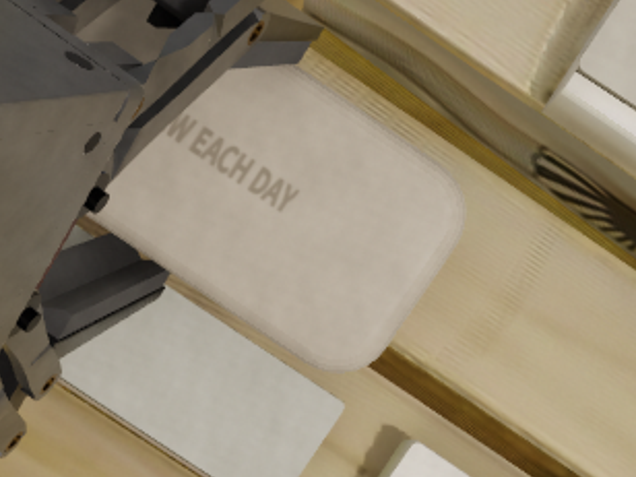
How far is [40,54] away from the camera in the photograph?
0.569 ft

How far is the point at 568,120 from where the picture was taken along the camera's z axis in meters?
0.310

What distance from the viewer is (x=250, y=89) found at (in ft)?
0.987

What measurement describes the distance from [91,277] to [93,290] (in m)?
0.012

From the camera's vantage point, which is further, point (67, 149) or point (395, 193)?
point (395, 193)

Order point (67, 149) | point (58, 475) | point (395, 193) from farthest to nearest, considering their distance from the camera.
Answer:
point (58, 475), point (395, 193), point (67, 149)

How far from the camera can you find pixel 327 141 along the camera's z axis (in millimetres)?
300

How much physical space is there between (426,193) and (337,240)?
0.027 metres

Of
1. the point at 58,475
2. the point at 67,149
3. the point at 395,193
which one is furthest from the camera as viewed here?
the point at 58,475

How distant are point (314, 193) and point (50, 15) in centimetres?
11.4

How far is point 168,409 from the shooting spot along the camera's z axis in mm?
382

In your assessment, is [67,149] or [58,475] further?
[58,475]

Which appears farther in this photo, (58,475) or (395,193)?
(58,475)

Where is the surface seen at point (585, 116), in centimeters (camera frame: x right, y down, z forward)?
(7.2, -3.3, 30.1)

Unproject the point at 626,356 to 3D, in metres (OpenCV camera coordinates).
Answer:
(0.103, 0.039, 0.368)

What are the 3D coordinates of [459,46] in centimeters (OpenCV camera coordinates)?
(4.0, -5.4, 32.0)

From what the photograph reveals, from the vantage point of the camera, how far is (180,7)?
23.5 cm

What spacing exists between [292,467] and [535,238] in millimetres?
113

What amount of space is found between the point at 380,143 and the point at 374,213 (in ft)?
0.062

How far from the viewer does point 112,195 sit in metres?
0.303

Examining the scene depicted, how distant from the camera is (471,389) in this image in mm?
361

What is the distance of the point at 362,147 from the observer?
300mm
